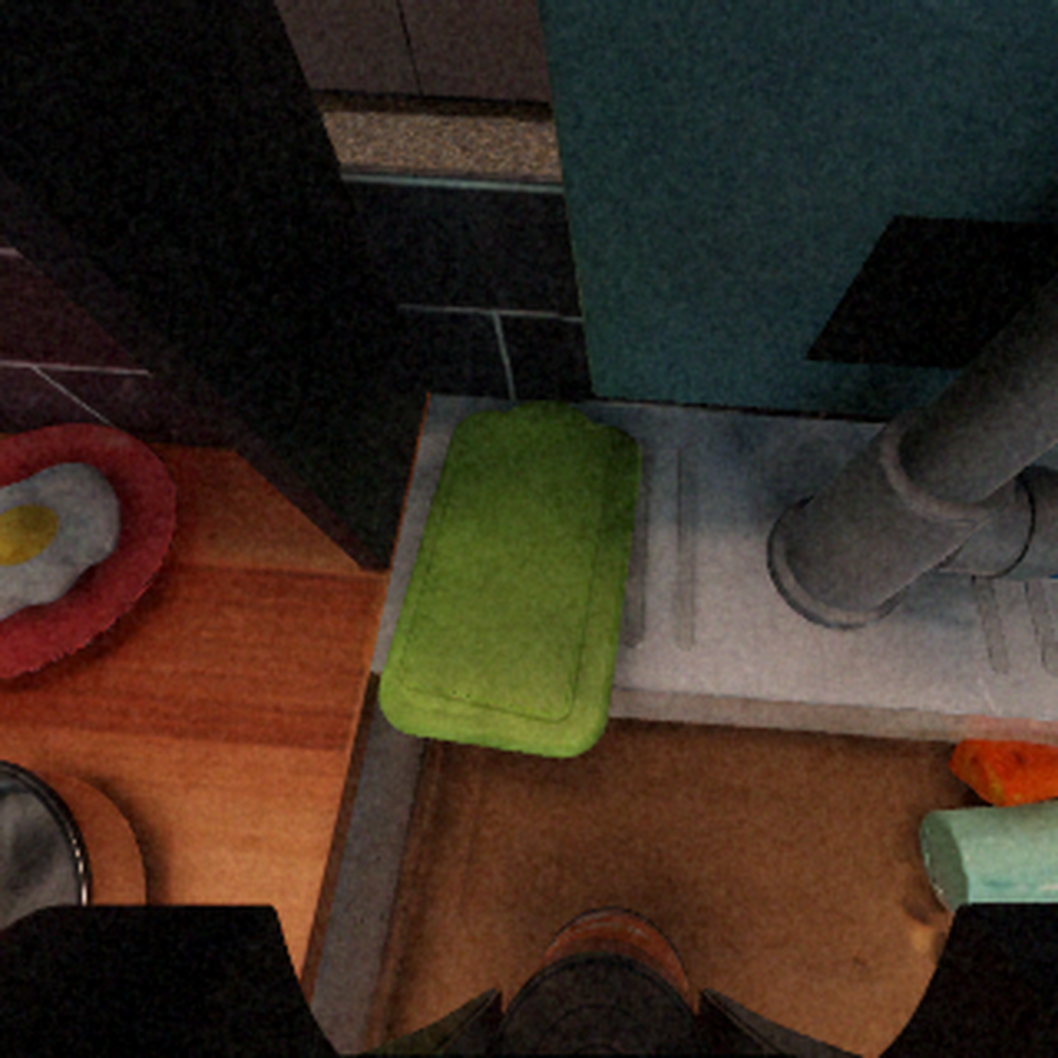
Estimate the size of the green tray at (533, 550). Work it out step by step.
Actual span ≈ 12.7 cm
Edge pixels: (487, 746), (541, 400)
Span in the image = sqrt((541 - 487)^2 + (746 - 400)^2) = 350 px
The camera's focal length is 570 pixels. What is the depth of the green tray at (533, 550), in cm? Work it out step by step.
Depth = focal length * actual span / span in the image = 570 * 12.7 / 350 = 20.7 cm
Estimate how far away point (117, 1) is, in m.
0.09
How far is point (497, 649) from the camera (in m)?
0.19
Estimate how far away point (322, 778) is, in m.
0.18
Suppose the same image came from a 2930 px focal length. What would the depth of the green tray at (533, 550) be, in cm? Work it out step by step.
Depth = focal length * actual span / span in the image = 2930 * 12.7 / 350 = 106.3 cm
